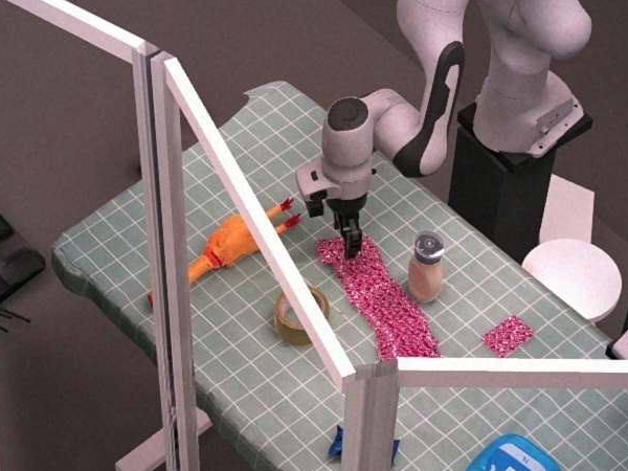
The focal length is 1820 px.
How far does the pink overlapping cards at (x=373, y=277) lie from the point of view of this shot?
3.4 meters
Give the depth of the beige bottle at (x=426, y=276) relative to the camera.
3.3 meters
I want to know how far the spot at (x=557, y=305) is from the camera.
3.3 meters
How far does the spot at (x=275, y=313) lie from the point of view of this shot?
3.2 meters
